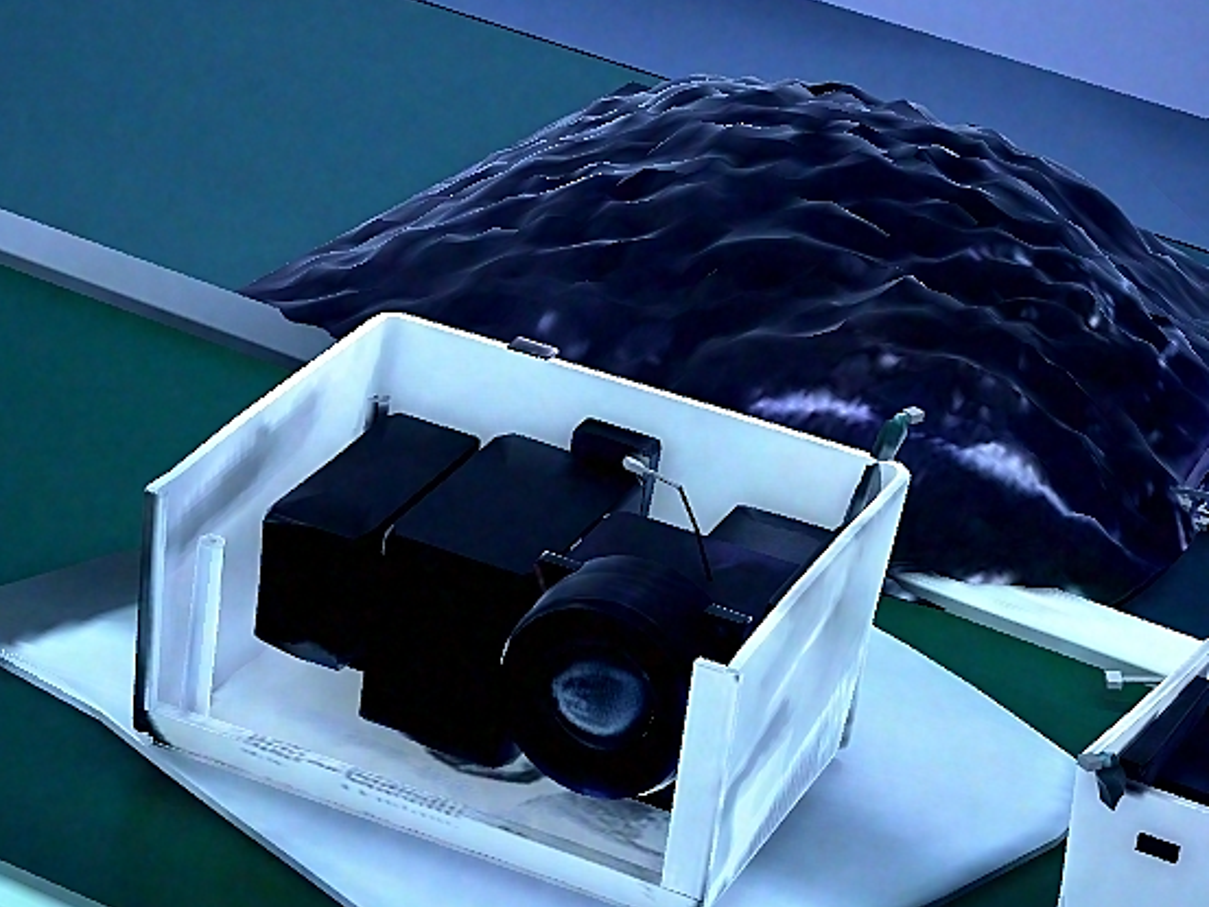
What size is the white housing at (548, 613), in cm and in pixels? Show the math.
Actual size ≈ 27.8 cm
Edges: (142, 522), (860, 684)
Size in pixels = √((860 − 142)² + (684 − 522)²) = 736 px
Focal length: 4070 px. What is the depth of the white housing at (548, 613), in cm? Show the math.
Distance from the camera = focal length × actual size / size in pixels = 4070 × 27.8 / 736 = 153.7 cm
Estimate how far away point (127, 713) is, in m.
1.542
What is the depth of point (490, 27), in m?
2.285
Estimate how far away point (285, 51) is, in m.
2.209
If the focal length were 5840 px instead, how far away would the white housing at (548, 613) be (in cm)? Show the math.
Distance from the camera = focal length × actual size / size in pixels = 5840 × 27.8 / 736 = 220.6 cm
